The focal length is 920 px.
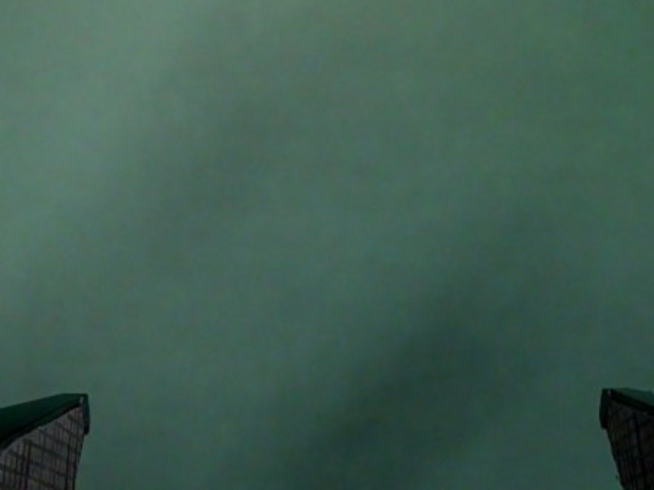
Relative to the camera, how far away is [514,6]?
0.158 m

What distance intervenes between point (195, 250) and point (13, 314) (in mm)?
39

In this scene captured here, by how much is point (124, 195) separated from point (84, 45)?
1.11 inches

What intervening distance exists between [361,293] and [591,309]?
0.149ft

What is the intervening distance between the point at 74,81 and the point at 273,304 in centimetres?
5.6

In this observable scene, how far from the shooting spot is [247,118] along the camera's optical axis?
16.4 centimetres

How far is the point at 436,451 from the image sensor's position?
0.630 feet

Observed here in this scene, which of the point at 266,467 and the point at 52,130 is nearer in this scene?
the point at 52,130

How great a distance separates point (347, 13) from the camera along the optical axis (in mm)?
158

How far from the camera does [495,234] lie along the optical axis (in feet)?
0.570

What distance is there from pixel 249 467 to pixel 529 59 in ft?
0.328

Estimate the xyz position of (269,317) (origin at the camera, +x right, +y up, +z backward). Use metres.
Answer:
(-0.011, -0.014, -0.179)

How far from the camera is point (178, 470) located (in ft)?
0.631

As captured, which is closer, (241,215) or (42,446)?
(42,446)

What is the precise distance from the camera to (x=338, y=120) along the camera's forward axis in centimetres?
16.5

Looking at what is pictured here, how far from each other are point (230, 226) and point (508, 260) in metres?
0.054

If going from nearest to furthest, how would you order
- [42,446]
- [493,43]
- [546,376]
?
[42,446], [493,43], [546,376]

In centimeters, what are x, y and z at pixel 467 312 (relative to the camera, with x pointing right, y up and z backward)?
(2.7, -1.3, -18.0)

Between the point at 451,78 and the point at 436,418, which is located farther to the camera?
the point at 436,418

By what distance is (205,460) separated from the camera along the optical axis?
0.629ft

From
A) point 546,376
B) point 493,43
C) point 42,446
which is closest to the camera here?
point 42,446

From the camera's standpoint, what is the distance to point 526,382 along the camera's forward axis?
0.186m

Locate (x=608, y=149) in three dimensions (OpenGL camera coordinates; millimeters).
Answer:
(52, 18, -168)
